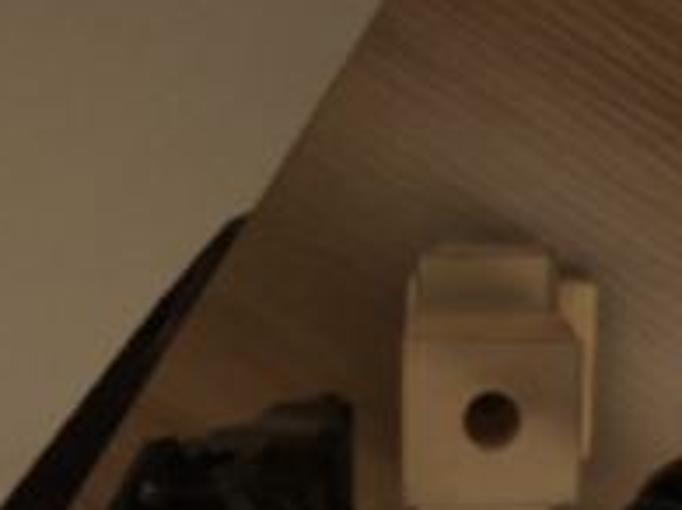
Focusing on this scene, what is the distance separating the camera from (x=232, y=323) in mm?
322

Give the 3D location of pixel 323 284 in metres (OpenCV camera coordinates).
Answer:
(-0.004, 0.007, 0.319)

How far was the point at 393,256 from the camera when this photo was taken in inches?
12.46

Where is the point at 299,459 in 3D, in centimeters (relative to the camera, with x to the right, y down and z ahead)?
(-0.5, 2.4, 15.6)

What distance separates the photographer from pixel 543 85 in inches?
12.19

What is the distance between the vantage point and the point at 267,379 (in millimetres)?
322

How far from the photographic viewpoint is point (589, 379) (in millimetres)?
304

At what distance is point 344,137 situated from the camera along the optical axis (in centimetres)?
31.6

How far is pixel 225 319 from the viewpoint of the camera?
0.32 meters

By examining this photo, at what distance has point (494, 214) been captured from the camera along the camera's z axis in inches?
12.33
